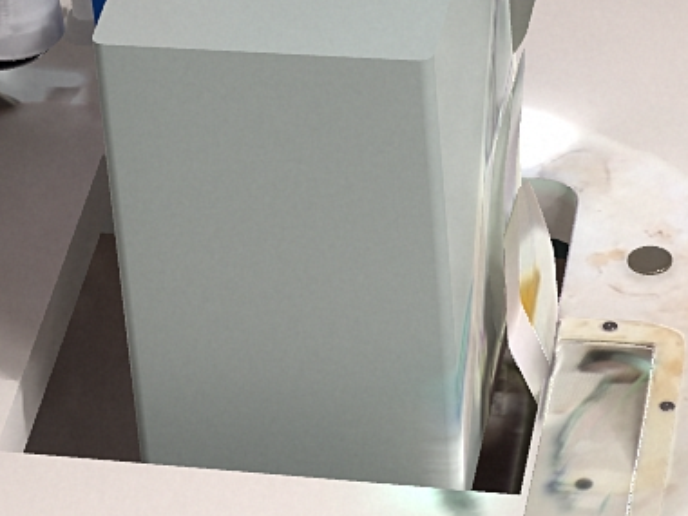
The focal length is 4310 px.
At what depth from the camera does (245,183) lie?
2112mm

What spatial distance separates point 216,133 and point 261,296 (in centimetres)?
9.5

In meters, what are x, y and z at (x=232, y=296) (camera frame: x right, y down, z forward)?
(-0.055, 0.019, 2.150)

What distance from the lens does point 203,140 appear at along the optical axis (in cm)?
210.2

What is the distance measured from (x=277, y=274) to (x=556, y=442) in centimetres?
16.6

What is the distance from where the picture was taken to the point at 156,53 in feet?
6.822

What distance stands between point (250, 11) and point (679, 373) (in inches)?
11.84

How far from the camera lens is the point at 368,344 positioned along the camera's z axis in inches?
84.72

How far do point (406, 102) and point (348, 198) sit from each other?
64 mm

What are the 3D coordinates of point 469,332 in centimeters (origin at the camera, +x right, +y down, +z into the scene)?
(6.4, 3.8, 219.3)

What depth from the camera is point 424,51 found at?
2064 mm

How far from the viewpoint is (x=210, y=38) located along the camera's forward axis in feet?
6.828

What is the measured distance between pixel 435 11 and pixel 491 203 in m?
0.179

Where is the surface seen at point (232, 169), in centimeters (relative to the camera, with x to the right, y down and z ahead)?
(-5.4, -4.3, 210.9)

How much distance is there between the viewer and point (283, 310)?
214.9cm

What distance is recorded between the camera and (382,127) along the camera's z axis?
6.830 ft

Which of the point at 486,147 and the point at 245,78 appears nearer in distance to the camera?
the point at 245,78

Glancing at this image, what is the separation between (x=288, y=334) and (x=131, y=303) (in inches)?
3.16

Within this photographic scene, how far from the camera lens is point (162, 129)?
210.3cm
